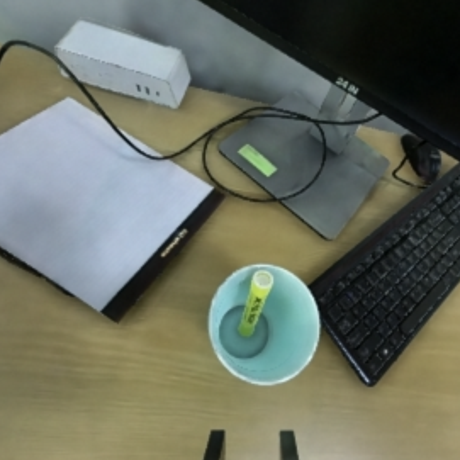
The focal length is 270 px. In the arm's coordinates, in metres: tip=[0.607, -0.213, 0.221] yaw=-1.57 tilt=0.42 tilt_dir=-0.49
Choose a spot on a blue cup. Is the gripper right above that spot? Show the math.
Blue cup: pixel (289, 321)
Where the gripper would land: (221, 400)
Offset right in the image ≈ 0.060 m
Offset up in the image ≈ 0.076 m
Image right, in the arm's axes = (cos(yaw), sin(yaw)) = (cos(-1.57), sin(-1.57)) = (0.001, -1.000)
Image up, in the arm's axes = (-sin(yaw), cos(yaw)) = (1.000, 0.001)
Move = offset right · image right + offset up · image up = 0.060 · (0.001, -1.000) + 0.076 · (1.000, 0.001) = (0.076, -0.060) m
Target = tip + move = (0.607, -0.213) + (0.076, -0.060) = (0.683, -0.273) m
Distance to move = √(0.076² + (-0.060)²) = 0.097 m
Lined up (within 0.02 m)? 0.097 ≥ 0.02, so no
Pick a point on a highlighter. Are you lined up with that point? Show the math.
Highlighter: pixel (252, 309)
Where the gripper would land: (221, 400)
Offset right in the image ≈ 0.018 m
Offset up in the image ≈ 0.085 m
Image right, in the arm's axes = (cos(yaw), sin(yaw)) = (cos(-1.57), sin(-1.57)) = (0.001, -1.000)
Image up, in the arm's axes = (-sin(yaw), cos(yaw)) = (1.000, 0.001)
Move = offset right · image right + offset up · image up = 0.018 · (0.001, -1.000) + 0.085 · (1.000, 0.001) = (0.085, -0.018) m
Target = tip + move = (0.607, -0.213) + (0.085, -0.018) = (0.692, -0.231) m
Distance to move = √(0.085² + (-0.018)²) = 0.087 m
Lined up (within 0.02 m)? 0.087 ≥ 0.02, so no
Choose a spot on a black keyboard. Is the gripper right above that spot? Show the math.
Black keyboard: pixel (430, 263)
Where the gripper would land: (221, 400)
Offset right in the image ≈ 0.300 m
Offset up in the image ≈ 0.168 m
Image right, in the arm's axes = (cos(yaw), sin(yaw)) = (cos(-1.57), sin(-1.57)) = (0.001, -1.000)
Image up, in the arm's axes = (-sin(yaw), cos(yaw)) = (1.000, 0.001)
Move = offset right · image right + offset up · image up = 0.300 · (0.001, -1.000) + 0.168 · (1.000, 0.001) = (0.168, -0.300) m
Target = tip + move = (0.607, -0.213) + (0.168, -0.300) = (0.775, -0.513) m
Distance to move = √(0.168² + (-0.300)²) = 0.344 m
Lined up (within 0.02 m)? 0.344 ≥ 0.02, so no
